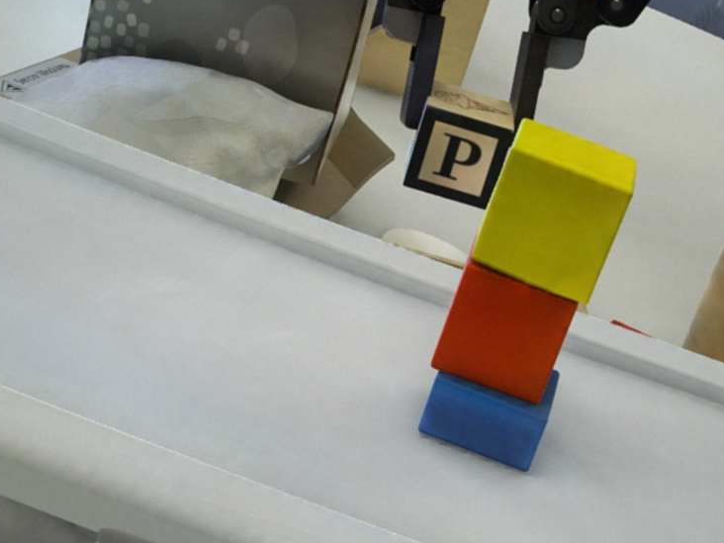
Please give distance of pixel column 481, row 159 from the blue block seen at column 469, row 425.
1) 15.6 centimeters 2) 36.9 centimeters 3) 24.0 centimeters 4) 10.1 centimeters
1

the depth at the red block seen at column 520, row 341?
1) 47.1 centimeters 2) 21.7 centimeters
1

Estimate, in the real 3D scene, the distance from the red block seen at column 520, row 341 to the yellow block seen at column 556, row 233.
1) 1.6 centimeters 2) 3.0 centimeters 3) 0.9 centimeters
2

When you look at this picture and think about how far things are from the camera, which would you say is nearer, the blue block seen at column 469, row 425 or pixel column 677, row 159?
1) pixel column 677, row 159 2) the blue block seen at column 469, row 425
2

